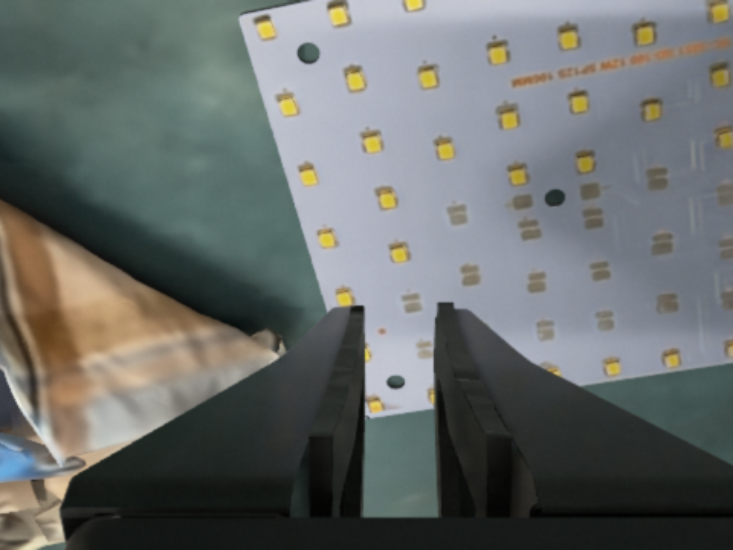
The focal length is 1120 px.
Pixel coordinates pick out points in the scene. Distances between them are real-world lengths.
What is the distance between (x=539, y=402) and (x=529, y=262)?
108 millimetres

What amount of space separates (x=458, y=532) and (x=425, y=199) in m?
0.130

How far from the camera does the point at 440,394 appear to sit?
0.168 metres

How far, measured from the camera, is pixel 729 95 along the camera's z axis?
206 millimetres

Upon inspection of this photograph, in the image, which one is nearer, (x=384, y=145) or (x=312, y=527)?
(x=312, y=527)

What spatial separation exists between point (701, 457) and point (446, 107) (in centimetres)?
11.5

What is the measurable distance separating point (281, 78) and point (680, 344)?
10.4 centimetres

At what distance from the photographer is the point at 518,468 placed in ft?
0.358

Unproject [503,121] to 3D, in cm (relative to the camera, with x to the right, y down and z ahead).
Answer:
(2.6, -2.9, 20.9)

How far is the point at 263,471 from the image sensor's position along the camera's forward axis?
10.3 centimetres

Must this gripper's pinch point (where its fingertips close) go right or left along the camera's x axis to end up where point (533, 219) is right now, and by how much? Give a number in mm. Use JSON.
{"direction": "right", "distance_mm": 28}

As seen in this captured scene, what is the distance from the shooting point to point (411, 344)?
0.795 feet

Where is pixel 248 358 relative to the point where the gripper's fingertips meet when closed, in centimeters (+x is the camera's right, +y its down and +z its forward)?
(-2.9, 0.7, 4.7)

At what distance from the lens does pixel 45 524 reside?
263 mm

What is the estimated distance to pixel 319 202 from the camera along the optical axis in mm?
221

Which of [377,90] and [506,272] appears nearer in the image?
[377,90]

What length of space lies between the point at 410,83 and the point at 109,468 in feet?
0.391

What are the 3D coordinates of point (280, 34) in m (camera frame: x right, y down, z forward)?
(-0.015, -0.043, 0.201)

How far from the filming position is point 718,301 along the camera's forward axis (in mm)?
234

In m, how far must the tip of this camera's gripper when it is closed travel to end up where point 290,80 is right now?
0.057

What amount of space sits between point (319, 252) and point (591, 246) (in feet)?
0.181

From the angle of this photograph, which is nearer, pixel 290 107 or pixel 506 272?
pixel 290 107

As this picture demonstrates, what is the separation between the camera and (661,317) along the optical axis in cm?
23.7

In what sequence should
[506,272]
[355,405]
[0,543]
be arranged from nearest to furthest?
[355,405]
[506,272]
[0,543]

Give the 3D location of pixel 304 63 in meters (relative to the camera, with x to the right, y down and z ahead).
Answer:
(-0.011, -0.038, 0.204)

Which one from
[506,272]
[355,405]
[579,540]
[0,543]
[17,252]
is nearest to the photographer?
[579,540]

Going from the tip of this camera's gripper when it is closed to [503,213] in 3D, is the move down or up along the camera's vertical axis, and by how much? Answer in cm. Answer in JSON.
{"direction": "up", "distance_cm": 2.2}
